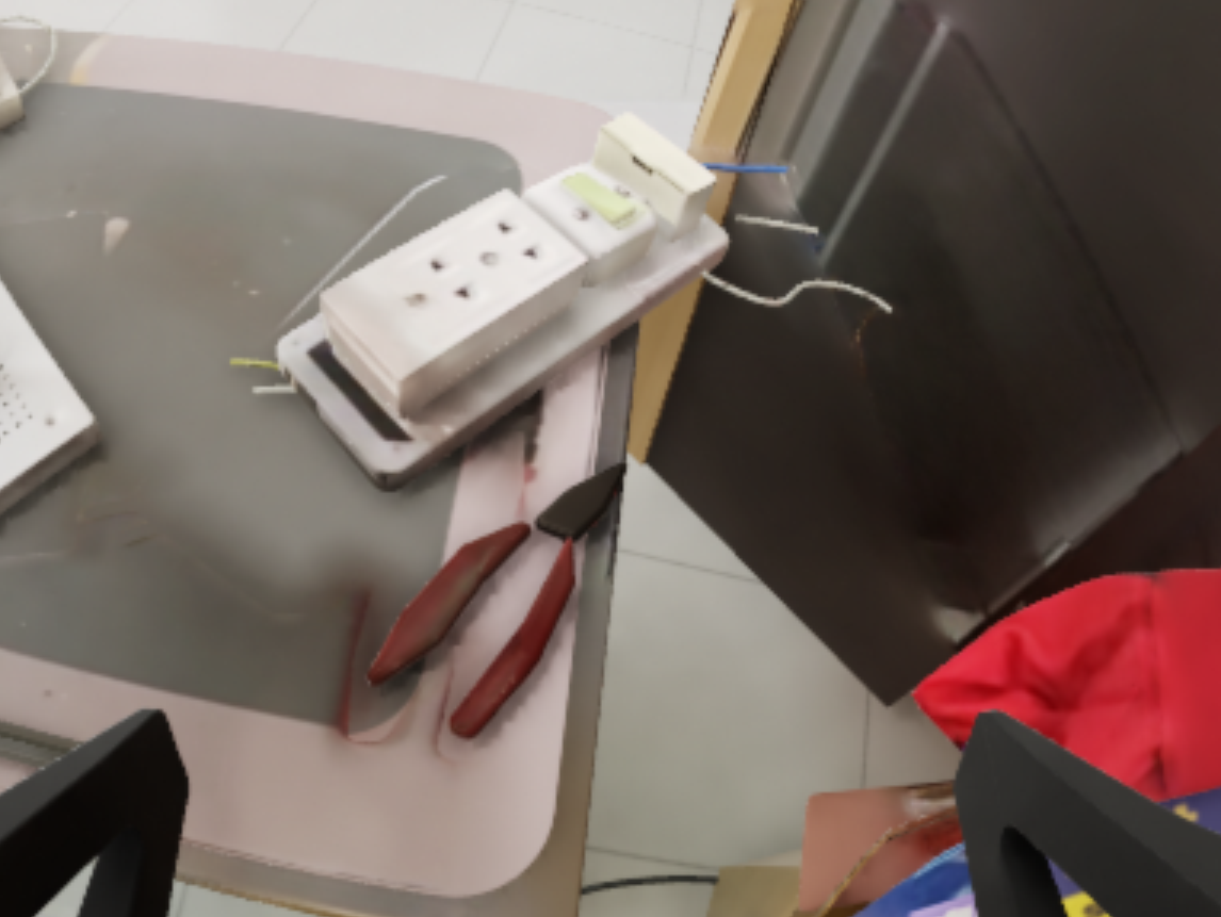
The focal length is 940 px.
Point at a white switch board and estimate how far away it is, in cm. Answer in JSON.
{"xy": [468, 359], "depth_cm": 34.4}
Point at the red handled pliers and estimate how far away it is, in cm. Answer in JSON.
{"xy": [525, 650], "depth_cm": 31.2}
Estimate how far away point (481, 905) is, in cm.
27.6
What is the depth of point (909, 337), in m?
0.65
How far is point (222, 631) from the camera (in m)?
0.30
